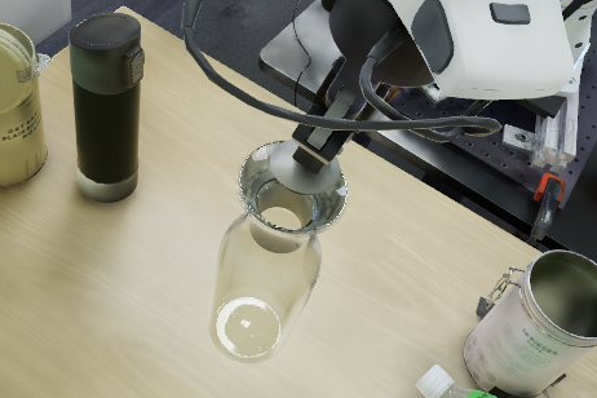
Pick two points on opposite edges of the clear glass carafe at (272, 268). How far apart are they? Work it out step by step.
True span ≈ 8.6 cm
Opposite edges: (218, 251), (316, 282)
Span in pixels = √((316 − 218)² + (282 − 251)²) = 103 px
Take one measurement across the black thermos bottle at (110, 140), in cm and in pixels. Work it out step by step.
True span ≈ 6.0 cm
Opposite edges: (76, 140), (138, 140)
Span in pixels = 138 − 76 = 62 px
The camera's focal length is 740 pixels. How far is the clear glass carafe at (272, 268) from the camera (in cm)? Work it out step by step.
Distance = focal length × true span ÷ span in pixels = 740 × 8.6 ÷ 103 = 61.8 cm
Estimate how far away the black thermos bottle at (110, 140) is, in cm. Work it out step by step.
Distance = focal length × true span ÷ span in pixels = 740 × 6.0 ÷ 62 = 71.6 cm
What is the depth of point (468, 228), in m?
0.874
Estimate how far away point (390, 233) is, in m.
0.848
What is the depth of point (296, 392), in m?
0.712
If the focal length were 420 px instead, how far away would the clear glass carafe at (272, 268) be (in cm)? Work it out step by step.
Distance = focal length × true span ÷ span in pixels = 420 × 8.6 ÷ 103 = 35.1 cm
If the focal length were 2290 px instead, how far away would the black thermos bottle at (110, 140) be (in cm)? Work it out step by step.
Distance = focal length × true span ÷ span in pixels = 2290 × 6.0 ÷ 62 = 221.6 cm
